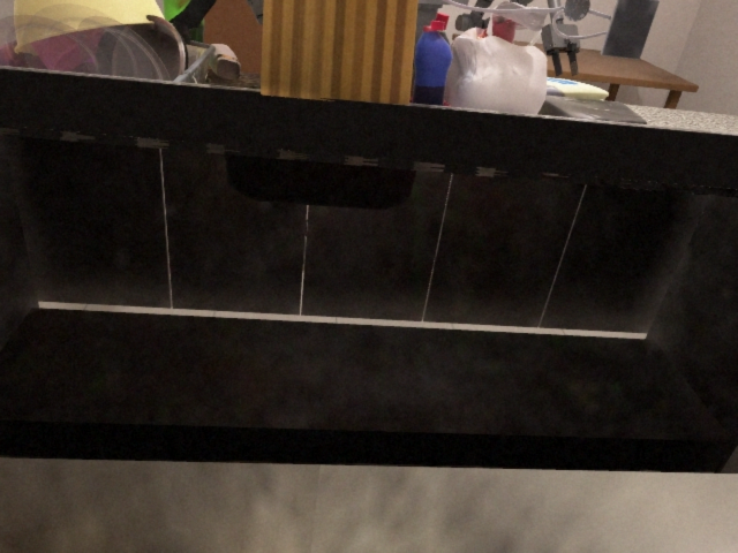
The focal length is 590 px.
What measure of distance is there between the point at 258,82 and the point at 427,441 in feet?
3.506

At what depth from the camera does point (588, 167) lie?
120.5 centimetres

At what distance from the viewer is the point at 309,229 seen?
183.2 cm

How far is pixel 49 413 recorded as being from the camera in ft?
4.925

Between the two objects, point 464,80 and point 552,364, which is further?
point 552,364

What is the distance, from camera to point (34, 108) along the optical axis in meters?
1.064

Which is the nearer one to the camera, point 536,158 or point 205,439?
point 536,158

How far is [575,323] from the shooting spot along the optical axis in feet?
6.913

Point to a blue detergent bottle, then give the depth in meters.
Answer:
(429, 60), 1.104 meters

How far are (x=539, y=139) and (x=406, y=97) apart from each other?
0.281m

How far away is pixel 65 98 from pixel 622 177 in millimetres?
1095

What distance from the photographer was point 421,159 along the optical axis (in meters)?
1.169

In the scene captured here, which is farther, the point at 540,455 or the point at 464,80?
the point at 540,455

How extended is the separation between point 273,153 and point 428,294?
0.986 m

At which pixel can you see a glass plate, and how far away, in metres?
[159,68], 1.069 metres

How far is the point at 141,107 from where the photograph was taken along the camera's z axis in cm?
107.7

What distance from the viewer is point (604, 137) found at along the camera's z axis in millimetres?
1172

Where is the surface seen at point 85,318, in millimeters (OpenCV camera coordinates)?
(-889, 132, 1840)

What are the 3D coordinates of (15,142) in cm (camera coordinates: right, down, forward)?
(-97.9, -37.2, 162.3)
